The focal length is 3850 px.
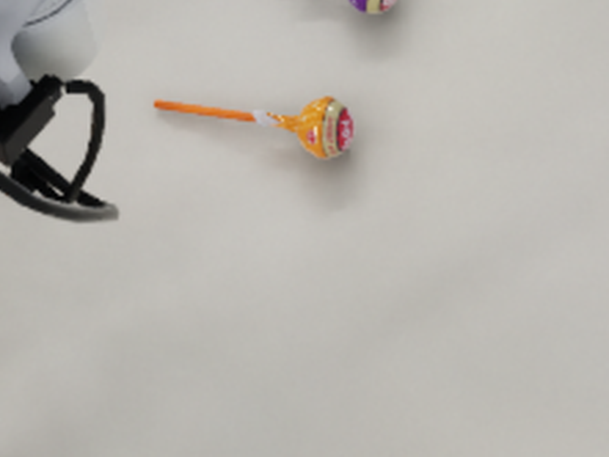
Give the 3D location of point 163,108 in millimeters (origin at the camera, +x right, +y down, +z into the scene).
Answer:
(-61, -52, 1686)

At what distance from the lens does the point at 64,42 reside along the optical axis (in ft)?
4.361

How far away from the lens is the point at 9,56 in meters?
1.310

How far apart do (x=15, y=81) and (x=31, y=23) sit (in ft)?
0.068

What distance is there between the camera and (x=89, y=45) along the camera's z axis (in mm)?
1344

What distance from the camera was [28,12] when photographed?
51.74 inches

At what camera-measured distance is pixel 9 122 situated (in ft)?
4.306

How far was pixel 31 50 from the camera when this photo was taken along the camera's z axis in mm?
1324

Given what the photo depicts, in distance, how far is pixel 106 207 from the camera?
1.332 m

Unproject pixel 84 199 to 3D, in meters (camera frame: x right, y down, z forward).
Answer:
(-0.079, -0.010, 1.388)

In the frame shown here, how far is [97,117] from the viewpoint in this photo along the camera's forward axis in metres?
1.345

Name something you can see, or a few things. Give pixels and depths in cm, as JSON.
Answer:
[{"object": "orange lollipop", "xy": [318, 136], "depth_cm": 165.2}]
